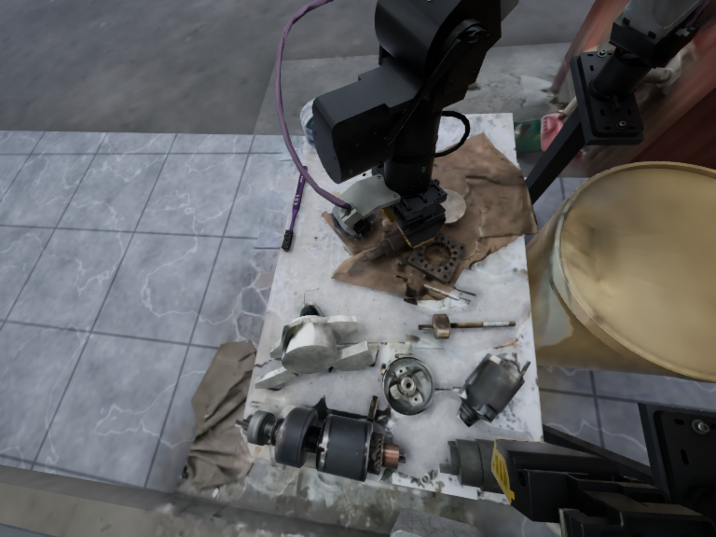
### How far is the pale metal housing at (x=309, y=356) from the brown square metal stator at (x=446, y=273)? Answer in centimetres.
23.1

### In this picture, how far from the camera is the dark grey cylinder at (x=493, y=391)? Answer in centimetres.
31.7

### Along the viewing direction, how far away is the round metal cup at (x=419, y=385)? Answer in centimetres.
37.0

